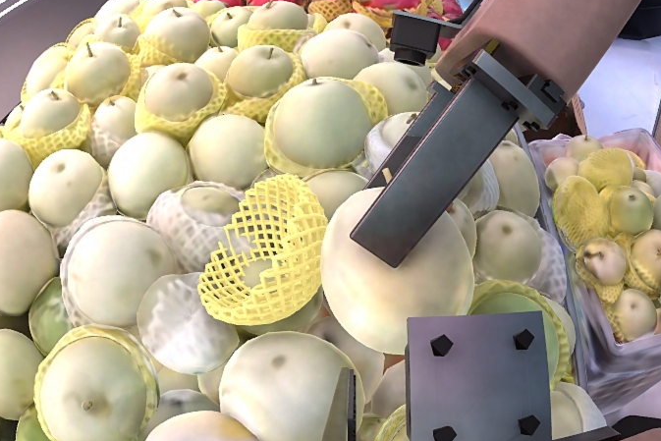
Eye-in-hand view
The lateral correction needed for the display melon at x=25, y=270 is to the left.
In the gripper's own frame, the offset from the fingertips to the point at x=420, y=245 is 0.3 inches to the right, 2.8 inches up and 0.2 inches forward.
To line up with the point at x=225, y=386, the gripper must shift left.
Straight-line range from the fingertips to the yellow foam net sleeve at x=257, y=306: 3.7 inches.
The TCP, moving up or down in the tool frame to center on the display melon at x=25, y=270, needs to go 1.8 inches up.
